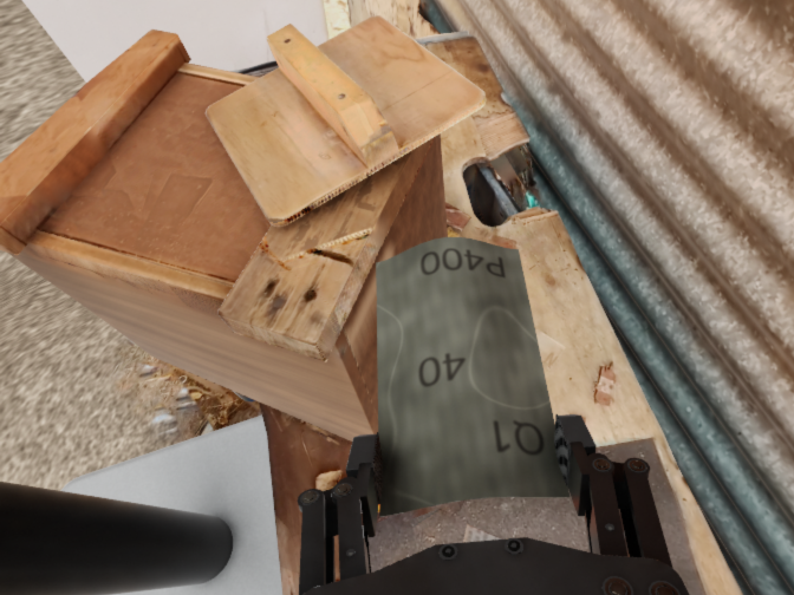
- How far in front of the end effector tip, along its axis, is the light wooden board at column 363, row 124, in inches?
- 5.9 in
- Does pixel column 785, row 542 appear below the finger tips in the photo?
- yes
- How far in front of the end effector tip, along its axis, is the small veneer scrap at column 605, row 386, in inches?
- 10.0 in
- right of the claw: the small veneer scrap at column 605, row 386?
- yes
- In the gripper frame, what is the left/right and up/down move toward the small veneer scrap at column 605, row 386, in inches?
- 6.2 in right, then 6.2 in down
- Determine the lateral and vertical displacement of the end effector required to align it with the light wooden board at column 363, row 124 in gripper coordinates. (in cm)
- 4.6 cm left, then 9.1 cm up
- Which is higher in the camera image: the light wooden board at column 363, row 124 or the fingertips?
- the light wooden board at column 363, row 124
